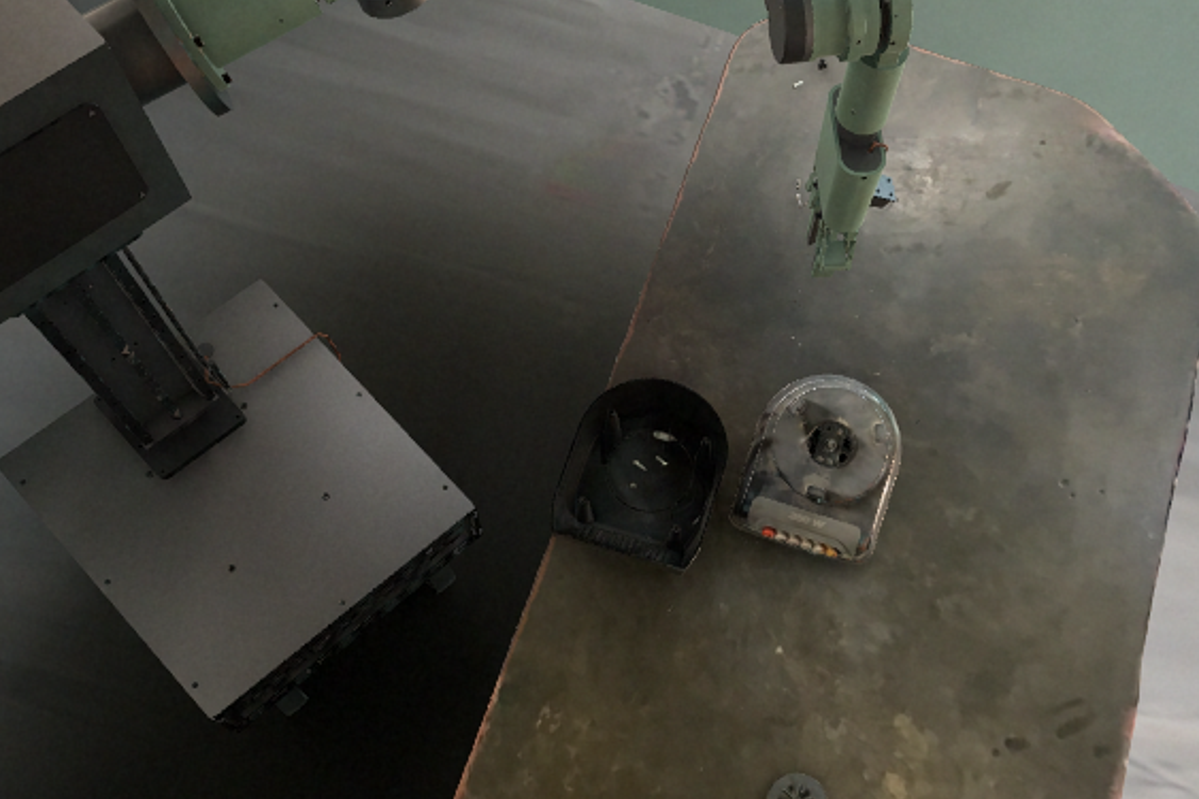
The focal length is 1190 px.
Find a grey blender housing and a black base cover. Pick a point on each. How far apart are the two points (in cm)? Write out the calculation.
Grey blender housing: pixel (823, 442), depth ≈ 115.0 cm
Black base cover: pixel (639, 501), depth ≈ 119.7 cm
Gap in the image plane ≈ 18.8 cm
Depth gap = 119.7 - 115.0 = 4.7 cm
Straight-line distance = sqrt(gap in the image plane^2 + depth gap^2) = sqrt(18.8^2 + 4.7^2) = 19.4 cm
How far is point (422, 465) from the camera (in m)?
2.01
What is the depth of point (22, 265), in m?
1.13
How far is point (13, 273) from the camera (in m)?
1.13
